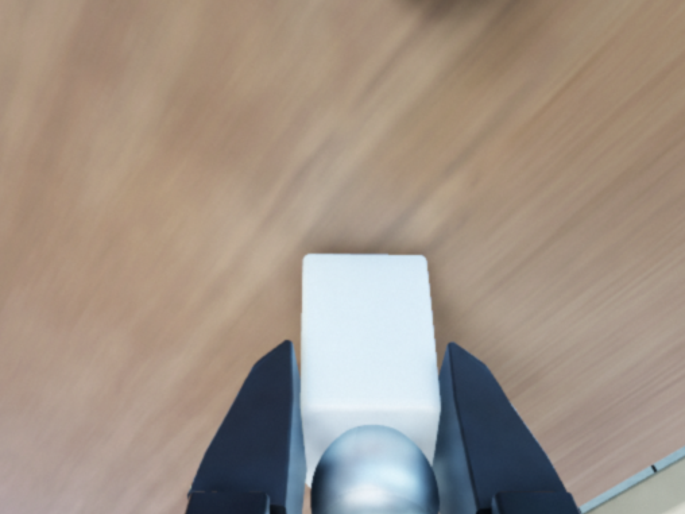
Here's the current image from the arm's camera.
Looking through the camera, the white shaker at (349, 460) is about nine centimetres away.
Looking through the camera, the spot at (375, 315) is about twelve centimetres away.
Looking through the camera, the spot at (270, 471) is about eight centimetres away.
